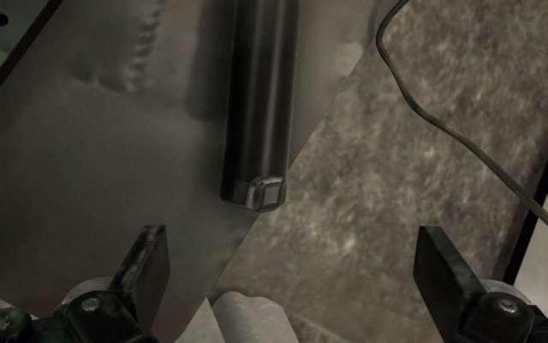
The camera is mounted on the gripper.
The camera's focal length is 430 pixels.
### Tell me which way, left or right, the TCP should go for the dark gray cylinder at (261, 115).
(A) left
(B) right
(A) left

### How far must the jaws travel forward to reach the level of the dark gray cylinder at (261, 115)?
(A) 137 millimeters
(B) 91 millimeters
(B) 91 millimeters

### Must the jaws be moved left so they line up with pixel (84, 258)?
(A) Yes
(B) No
(A) Yes

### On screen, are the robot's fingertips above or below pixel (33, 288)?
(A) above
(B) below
(A) above

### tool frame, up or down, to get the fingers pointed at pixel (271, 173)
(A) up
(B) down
(B) down

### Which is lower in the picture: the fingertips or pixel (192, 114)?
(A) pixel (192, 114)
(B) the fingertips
(B) the fingertips

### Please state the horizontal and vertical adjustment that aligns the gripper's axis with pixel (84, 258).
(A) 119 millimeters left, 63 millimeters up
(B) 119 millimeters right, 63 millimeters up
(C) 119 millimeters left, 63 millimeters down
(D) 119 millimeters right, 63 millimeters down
(C) 119 millimeters left, 63 millimeters down

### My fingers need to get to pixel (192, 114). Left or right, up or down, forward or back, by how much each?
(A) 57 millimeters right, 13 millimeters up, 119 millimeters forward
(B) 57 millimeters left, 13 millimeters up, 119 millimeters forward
(B) 57 millimeters left, 13 millimeters up, 119 millimeters forward

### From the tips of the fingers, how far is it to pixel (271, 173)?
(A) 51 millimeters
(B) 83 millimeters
(B) 83 millimeters

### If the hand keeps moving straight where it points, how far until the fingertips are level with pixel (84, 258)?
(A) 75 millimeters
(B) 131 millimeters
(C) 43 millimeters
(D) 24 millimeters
(A) 75 millimeters

